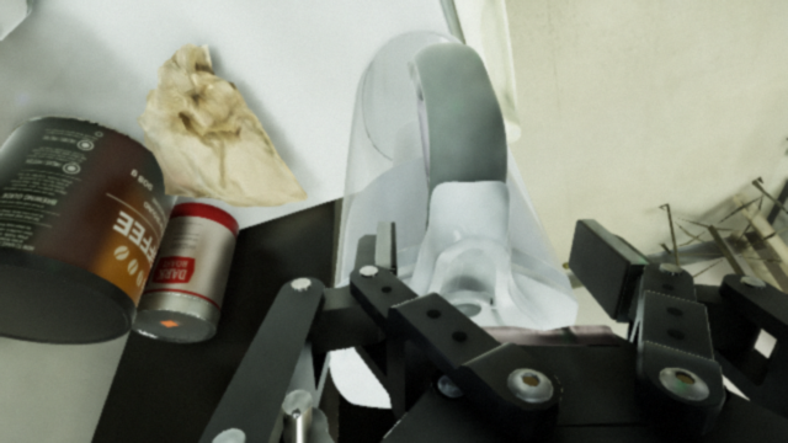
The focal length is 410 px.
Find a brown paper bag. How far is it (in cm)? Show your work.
Pixel: (235, 169)
Edge pixels: (157, 72), (244, 207)
Size in pixels = sqrt((244 - 157)^2 + (207 - 72)^2) = 161 px
Real size ≈ 14.0 cm
Depth = focal length * real size / size in pixels = 410 * 14.0 / 161 = 35.7 cm
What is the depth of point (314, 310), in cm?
10.2
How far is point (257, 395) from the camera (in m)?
0.077
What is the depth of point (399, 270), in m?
0.191
